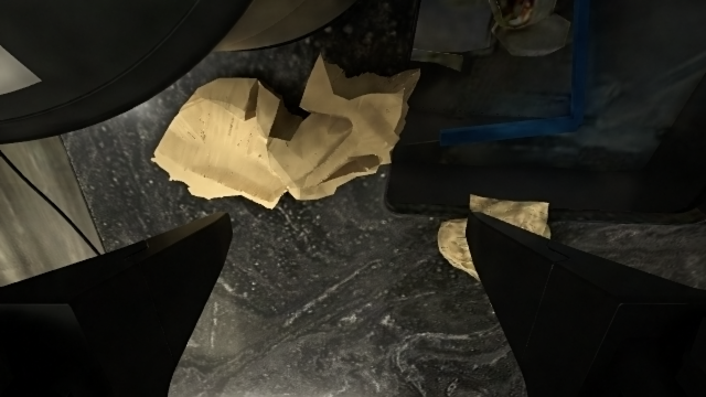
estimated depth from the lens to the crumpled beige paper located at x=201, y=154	9 inches
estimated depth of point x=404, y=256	11 inches
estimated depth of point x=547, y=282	4 inches
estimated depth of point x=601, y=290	3 inches
